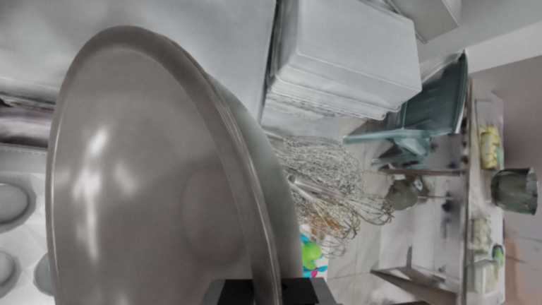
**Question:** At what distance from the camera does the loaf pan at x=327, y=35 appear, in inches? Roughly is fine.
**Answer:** 12 in

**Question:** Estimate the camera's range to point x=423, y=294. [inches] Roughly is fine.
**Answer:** 57 in

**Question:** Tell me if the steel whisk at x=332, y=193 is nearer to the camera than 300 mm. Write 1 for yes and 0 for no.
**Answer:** 0

